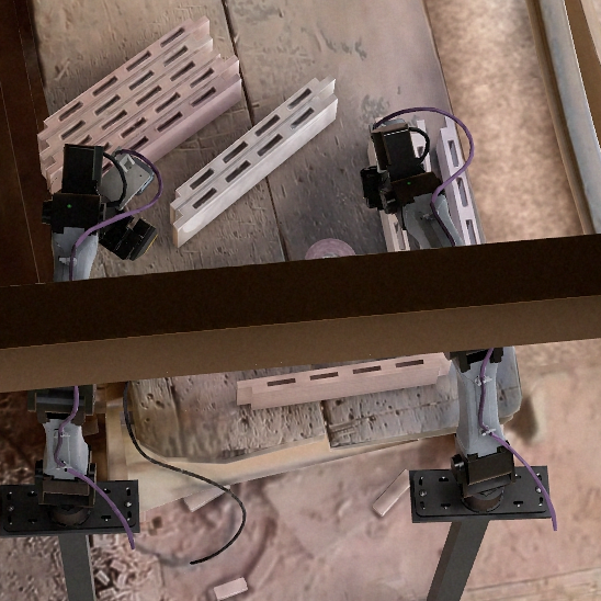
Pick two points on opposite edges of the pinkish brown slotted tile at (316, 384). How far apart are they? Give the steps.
True size ≈ 33.1 cm
Edges: (235, 397), (450, 365)
Apparent size = √((450 - 235)² + (397 - 365)²) = 217 px
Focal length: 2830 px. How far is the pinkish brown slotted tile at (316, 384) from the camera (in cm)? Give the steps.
Distance = focal length · true size / apparent size = 2830 · 33.1 / 217 = 431.7 cm
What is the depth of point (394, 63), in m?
4.534
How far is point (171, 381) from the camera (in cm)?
434.5
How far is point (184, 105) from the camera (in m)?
4.416
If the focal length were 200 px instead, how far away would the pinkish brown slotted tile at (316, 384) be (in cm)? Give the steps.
Distance = focal length · true size / apparent size = 200 · 33.1 / 217 = 30.5 cm
